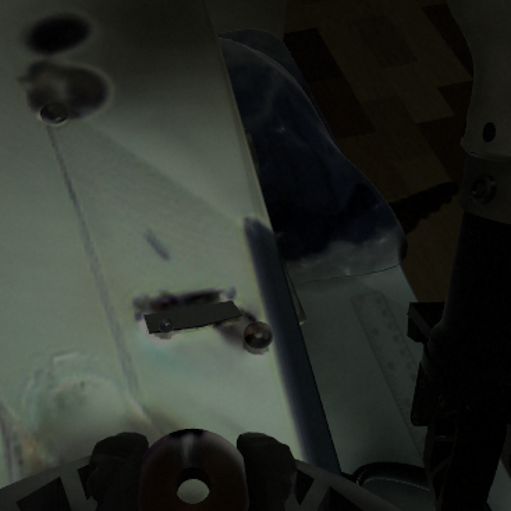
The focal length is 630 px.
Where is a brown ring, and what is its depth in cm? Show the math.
Pixel: (224, 469)
Endpoints: (139, 481), (246, 481)
Apparent size = 246 - 139 = 107 px
True size ≈ 1.9 cm
Depth = focal length * true size / apparent size = 630 * 1.9 / 107 = 11.2 cm
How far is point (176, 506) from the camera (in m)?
0.110
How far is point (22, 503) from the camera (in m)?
0.085
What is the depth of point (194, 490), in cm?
14.0
